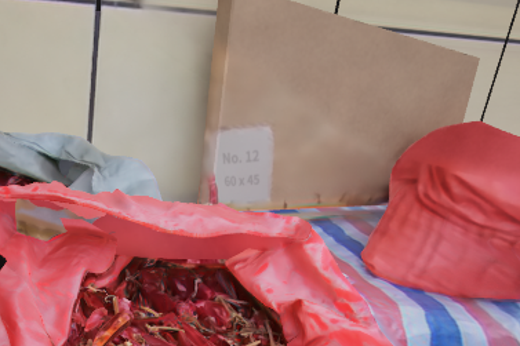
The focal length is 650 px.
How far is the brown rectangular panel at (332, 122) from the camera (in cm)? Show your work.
Physical size ≈ 42.0 cm
Endpoints: (319, 208), (350, 17)
Size in the image = √((350 − 319)² + (208 − 17)²) = 193 px
Depth = focal length × physical size / size in the image = 650 × 42.0 / 193 = 141.5 cm
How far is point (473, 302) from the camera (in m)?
1.315
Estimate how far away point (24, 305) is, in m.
0.735
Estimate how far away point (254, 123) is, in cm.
137.4
